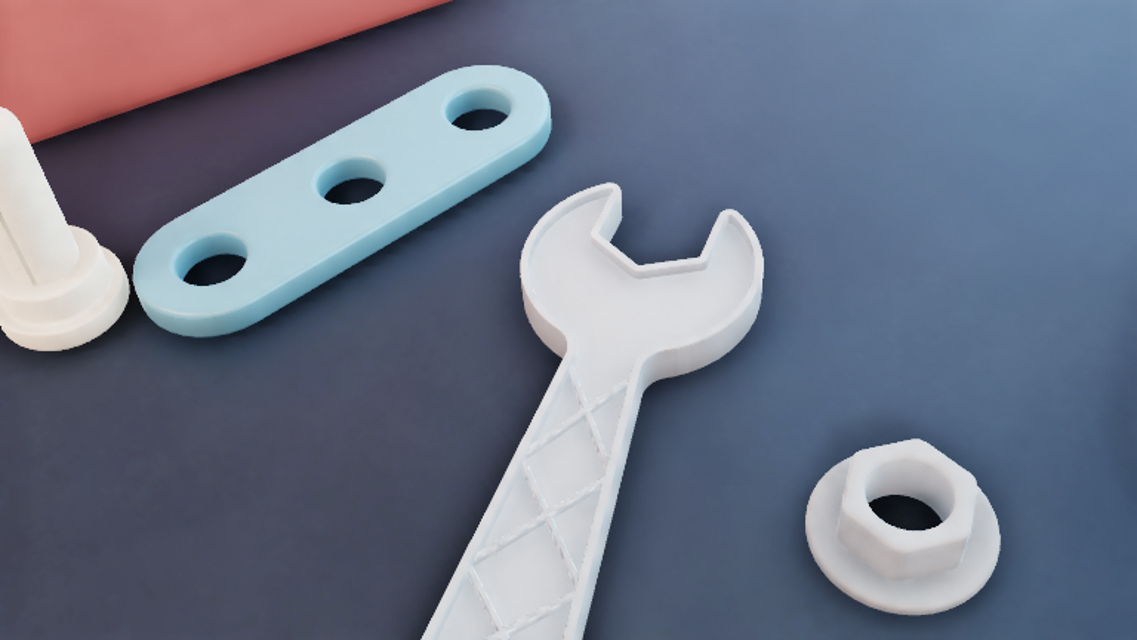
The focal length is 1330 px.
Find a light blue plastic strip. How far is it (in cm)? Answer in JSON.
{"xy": [444, 168], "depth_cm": 29.0}
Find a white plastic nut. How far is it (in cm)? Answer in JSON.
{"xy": [869, 548], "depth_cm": 22.1}
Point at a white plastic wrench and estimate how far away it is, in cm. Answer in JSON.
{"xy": [548, 574], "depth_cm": 22.3}
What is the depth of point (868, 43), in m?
0.324
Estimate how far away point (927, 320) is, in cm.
26.3
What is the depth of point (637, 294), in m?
0.264
